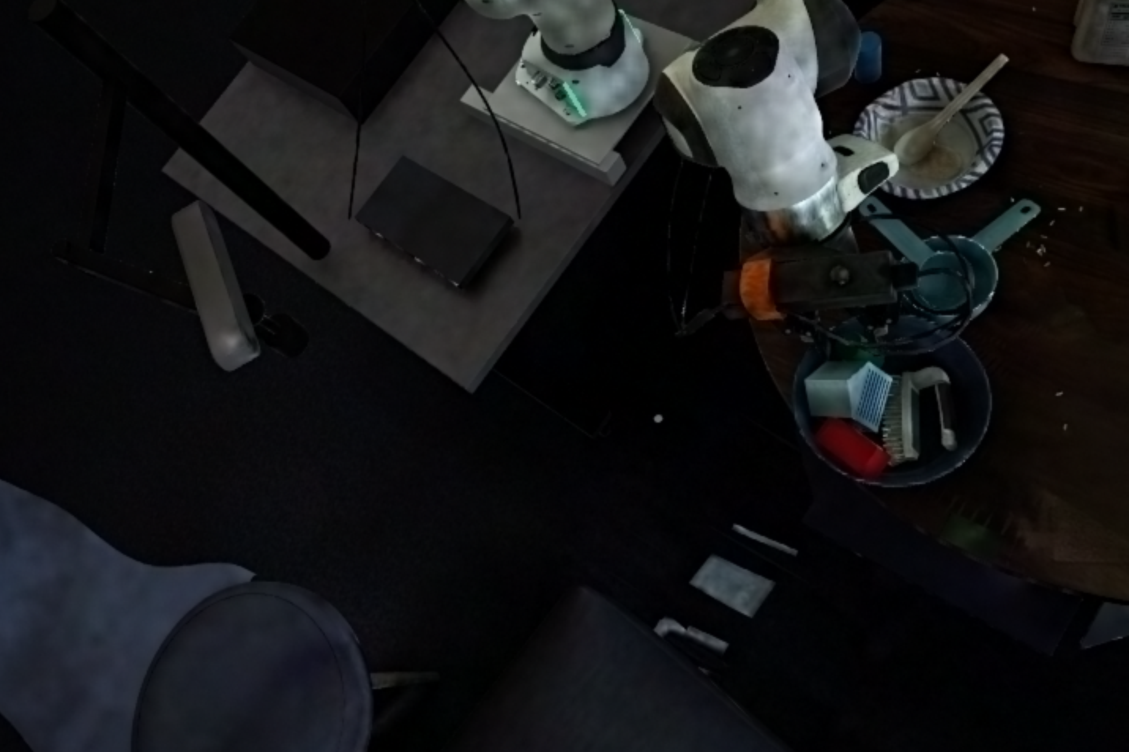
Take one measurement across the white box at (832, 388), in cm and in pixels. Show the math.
True span ~ 8.1 cm
Endpoints: (804, 381), (885, 401)
Span in pixels = sqrt((885 - 804)**2 + (401 - 381)**2) = 83 px
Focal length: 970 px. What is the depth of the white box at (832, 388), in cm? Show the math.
Distance = focal length * true span / span in pixels = 970 * 8.1 / 83 = 94.7 cm
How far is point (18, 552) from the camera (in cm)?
198.2
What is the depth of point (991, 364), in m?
0.968
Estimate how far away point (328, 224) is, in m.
1.707
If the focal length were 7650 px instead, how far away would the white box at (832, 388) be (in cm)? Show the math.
Distance = focal length * true span / span in pixels = 7650 * 8.1 / 83 = 746.6 cm
